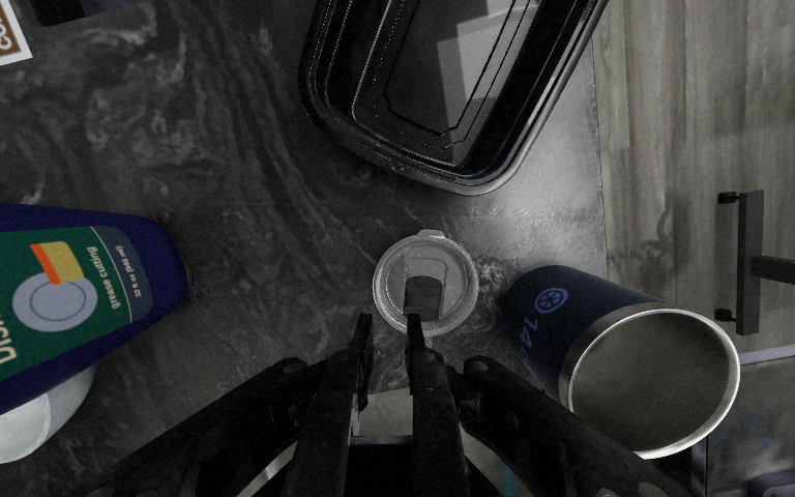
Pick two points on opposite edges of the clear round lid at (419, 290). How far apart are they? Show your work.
Physical span ≈ 8.7 cm
Endpoints: (388, 322), (462, 248)
Apparent span = √((462 − 388)² + (322 − 248)²) = 105 px
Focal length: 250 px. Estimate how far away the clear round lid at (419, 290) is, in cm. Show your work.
Depth = focal length × physical span / apparent span = 250 × 8.7 / 105 = 20.7 cm
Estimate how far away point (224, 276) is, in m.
0.228
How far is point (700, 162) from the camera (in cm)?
104.0
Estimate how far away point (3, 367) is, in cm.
12.0
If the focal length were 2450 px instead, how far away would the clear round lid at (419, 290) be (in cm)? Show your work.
Depth = focal length × physical span / apparent span = 2450 × 8.7 / 105 = 203.0 cm
